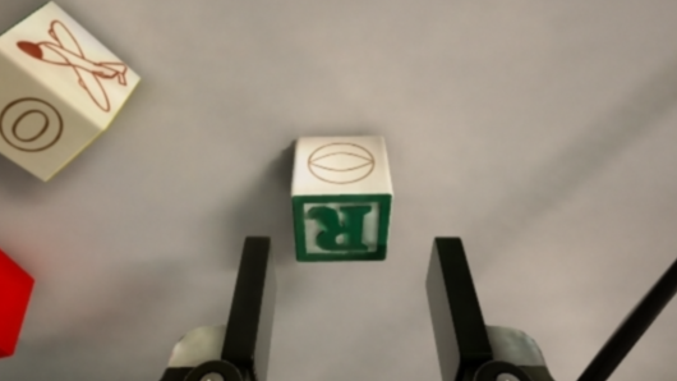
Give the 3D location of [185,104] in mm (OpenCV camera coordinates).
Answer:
(-50, -28, 151)

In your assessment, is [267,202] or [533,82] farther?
[267,202]

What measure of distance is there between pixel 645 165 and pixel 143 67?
17.6cm

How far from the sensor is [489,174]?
172 mm

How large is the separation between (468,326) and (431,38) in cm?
8.2

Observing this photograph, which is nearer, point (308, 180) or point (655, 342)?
point (308, 180)

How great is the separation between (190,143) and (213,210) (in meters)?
0.031

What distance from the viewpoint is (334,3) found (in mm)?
131

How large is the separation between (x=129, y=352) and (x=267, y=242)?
0.536ft

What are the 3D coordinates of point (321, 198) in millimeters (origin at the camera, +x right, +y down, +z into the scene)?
(-5, 2, 137)

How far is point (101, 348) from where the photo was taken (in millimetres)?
241

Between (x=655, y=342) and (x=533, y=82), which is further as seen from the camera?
(x=655, y=342)

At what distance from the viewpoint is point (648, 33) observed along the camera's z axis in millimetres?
139

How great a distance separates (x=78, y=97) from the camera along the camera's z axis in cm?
11.8

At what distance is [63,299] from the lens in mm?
215

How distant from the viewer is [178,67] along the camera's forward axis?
143mm

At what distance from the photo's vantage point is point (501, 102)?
0.153 m
